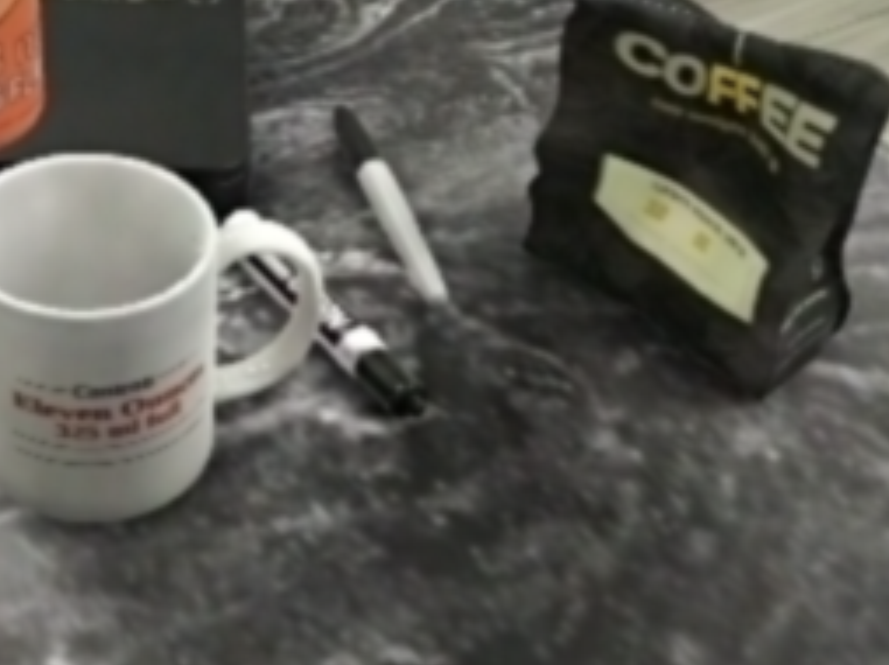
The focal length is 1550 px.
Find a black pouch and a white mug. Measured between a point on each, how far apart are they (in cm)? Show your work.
Black pouch: at (750, 236), depth: about 57.9 cm
White mug: at (40, 274), depth: about 53.5 cm
Difference in the image plane: about 25.3 cm
Depth difference = 57.9 - 53.5 = 4.4 cm
Straight-line distance = sqrt(difference in the image plane^2 + depth difference^2) = sqrt(25.3^2 + 4.4^2) = 25.7 cm
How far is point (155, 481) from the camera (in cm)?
52.1
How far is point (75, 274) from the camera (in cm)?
54.3
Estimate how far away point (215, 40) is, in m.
0.692
